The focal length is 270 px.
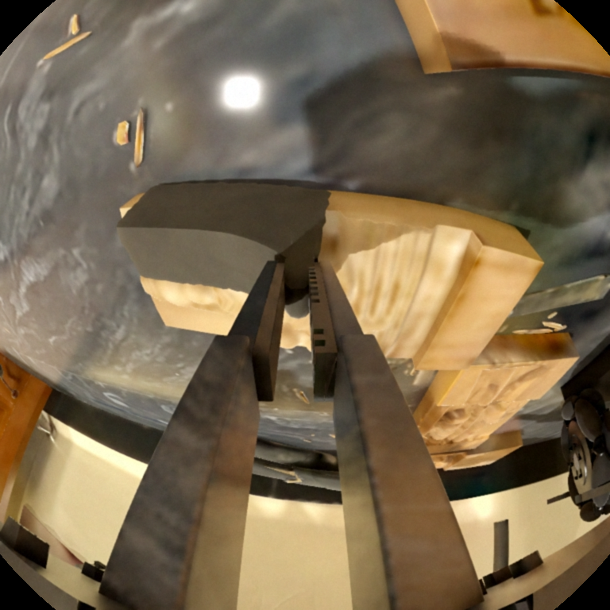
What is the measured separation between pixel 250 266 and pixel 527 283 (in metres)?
0.138

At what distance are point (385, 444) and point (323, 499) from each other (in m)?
0.596

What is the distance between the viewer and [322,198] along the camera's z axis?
0.373 ft

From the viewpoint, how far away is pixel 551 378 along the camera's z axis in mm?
179

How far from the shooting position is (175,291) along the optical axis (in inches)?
5.93

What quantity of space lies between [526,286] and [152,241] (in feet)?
0.628

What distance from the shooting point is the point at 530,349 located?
171mm

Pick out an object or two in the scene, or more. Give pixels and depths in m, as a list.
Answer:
- wood chip [137, 157]: 0.119 m
- flat grey strip [538, 298]: 0.151 m
- dark grey rolled sheets [293, 476]: 0.440 m

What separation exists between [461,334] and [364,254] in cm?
8.1

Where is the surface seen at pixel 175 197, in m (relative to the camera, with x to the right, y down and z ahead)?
(-0.066, -0.055, 0.121)

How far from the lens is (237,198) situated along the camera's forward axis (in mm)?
116

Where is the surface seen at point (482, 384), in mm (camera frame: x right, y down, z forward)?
(156, 69, 196)

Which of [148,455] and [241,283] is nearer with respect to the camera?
[241,283]

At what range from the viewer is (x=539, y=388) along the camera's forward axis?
0.192 metres

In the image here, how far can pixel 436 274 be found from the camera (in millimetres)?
123

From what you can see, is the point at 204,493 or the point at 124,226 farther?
the point at 124,226

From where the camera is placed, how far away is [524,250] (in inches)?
3.98
